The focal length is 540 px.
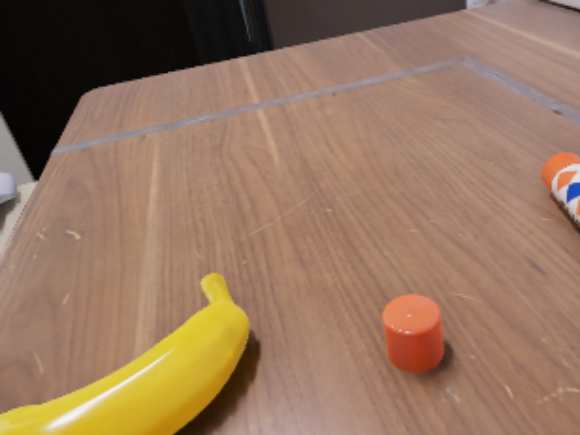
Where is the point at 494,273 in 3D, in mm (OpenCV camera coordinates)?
(114, 31, 293)

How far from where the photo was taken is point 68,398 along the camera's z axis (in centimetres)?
23.3

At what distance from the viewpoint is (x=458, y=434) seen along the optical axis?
21.8cm

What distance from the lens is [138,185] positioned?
47.7 centimetres

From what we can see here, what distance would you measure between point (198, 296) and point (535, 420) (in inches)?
7.69

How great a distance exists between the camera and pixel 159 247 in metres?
0.385

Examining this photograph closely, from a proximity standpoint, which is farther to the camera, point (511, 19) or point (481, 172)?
point (511, 19)

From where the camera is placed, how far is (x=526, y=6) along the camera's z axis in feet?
2.464

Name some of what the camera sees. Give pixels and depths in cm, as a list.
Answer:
- orange cylinder (413, 341): 23.8 cm
- yellow banana (98, 415): 22.3 cm

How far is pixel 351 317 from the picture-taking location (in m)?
0.288

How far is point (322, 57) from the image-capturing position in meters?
0.709

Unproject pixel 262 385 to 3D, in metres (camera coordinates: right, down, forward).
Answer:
(-0.013, 0.080, 0.261)

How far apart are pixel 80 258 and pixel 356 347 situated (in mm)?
221

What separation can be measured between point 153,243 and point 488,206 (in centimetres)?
23.2

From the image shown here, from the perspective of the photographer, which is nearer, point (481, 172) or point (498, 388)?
point (498, 388)

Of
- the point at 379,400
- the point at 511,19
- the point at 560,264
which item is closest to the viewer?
the point at 379,400

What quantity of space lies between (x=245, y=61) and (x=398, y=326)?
592 millimetres

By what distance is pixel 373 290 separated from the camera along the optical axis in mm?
302
